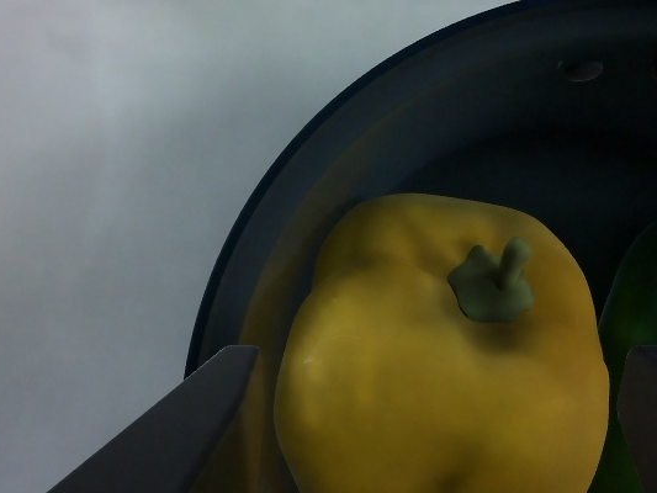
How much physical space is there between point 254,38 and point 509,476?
0.159 metres

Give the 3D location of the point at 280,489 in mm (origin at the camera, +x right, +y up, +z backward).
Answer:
(-12, -62, -168)

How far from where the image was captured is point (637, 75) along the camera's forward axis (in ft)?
0.489

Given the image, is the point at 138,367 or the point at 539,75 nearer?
the point at 539,75

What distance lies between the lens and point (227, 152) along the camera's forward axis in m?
0.218

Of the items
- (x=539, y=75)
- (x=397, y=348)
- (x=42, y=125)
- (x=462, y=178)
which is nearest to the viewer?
(x=397, y=348)

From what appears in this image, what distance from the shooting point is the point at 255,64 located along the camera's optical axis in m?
0.219

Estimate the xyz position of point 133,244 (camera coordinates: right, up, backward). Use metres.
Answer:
(-0.064, 0.001, -0.220)

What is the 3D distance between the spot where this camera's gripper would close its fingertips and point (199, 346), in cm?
5.9

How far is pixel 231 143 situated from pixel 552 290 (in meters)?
0.119

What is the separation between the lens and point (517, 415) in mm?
119

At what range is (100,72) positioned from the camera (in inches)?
8.87

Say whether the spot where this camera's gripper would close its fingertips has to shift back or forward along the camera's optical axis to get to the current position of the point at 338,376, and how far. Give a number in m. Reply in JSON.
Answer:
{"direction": "forward", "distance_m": 0.038}

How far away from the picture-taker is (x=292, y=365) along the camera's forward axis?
127mm

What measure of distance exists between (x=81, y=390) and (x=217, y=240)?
66 millimetres

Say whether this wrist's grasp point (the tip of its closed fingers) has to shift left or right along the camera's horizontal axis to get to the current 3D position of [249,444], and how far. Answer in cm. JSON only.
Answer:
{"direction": "left", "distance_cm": 2.2}

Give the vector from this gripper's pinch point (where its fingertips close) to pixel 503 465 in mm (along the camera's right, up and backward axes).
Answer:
(18, -23, -40)

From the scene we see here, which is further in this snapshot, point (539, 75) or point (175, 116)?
point (175, 116)

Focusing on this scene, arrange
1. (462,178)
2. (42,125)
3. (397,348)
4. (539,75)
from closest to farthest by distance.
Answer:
(397,348), (539,75), (462,178), (42,125)

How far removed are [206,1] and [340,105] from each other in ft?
0.391

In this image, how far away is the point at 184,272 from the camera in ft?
0.711

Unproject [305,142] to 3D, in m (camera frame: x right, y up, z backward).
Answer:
(-0.004, 0.020, -0.126)

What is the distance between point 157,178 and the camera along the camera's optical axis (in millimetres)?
220

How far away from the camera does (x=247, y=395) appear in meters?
0.068

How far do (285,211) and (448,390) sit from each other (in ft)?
0.155

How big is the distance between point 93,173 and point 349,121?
4.86 inches
